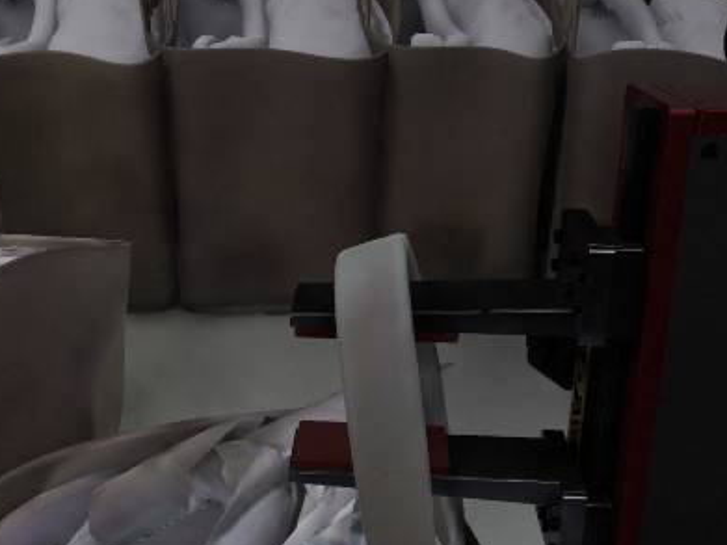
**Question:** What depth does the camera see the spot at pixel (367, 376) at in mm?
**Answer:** 222

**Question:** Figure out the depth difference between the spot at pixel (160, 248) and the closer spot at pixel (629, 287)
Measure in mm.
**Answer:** 791

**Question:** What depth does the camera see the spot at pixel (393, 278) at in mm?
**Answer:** 227

